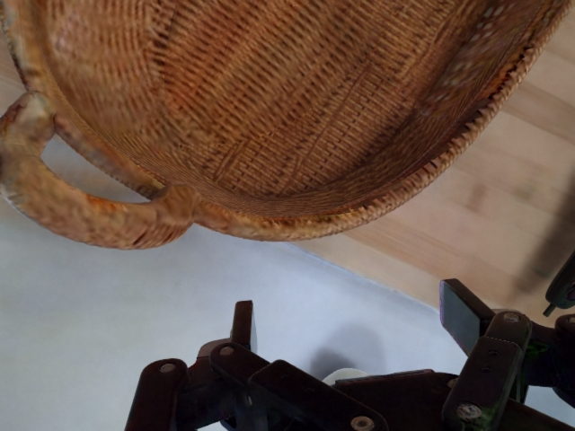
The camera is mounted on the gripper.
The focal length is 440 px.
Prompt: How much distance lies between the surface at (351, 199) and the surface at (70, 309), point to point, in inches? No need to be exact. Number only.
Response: 8

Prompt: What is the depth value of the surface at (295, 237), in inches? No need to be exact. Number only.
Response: 9

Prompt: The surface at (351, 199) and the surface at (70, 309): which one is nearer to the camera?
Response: surface at (351, 199)

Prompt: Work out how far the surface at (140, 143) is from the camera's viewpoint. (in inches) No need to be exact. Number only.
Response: 11

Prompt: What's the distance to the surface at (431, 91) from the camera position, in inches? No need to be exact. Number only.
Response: 11

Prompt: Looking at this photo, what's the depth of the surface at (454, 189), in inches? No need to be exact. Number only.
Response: 12

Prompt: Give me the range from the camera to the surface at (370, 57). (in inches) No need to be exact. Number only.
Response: 11

